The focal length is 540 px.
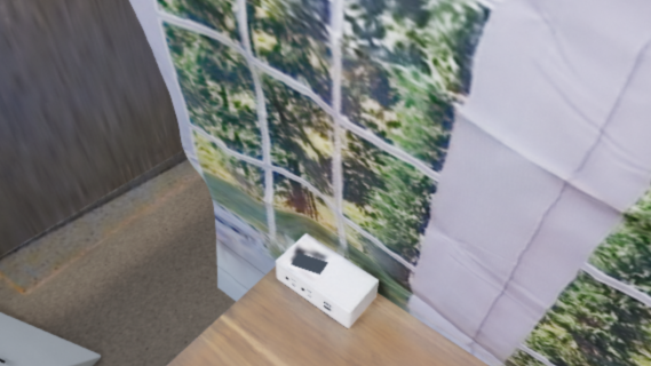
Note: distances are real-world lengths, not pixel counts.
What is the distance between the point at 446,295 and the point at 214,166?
1.470ft

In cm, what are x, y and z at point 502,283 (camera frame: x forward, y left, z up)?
(57.1, -19.1, -10.8)

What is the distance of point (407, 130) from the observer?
51.2 cm

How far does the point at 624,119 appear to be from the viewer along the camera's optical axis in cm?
35.0

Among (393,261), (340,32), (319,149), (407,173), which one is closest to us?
(340,32)

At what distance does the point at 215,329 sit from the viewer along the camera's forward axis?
77.4 centimetres

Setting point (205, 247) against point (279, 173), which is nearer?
point (279, 173)

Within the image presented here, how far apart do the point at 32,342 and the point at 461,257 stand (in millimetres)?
1378

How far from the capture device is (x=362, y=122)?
0.549 metres

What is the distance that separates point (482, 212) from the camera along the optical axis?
0.514 metres

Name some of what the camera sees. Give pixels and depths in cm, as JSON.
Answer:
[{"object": "light grey angular box", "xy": [42, 361], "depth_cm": 148.7}, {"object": "white small box", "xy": [335, 276], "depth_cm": 78.0}]

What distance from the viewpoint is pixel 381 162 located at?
0.573 m

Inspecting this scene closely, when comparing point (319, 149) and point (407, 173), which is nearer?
point (407, 173)

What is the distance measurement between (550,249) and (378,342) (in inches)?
13.69

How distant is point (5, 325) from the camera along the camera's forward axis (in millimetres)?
1544

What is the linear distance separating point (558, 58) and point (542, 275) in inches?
9.48

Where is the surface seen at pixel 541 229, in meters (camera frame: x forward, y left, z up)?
(0.470, -0.193, -0.041)

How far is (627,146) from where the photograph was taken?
1.180ft
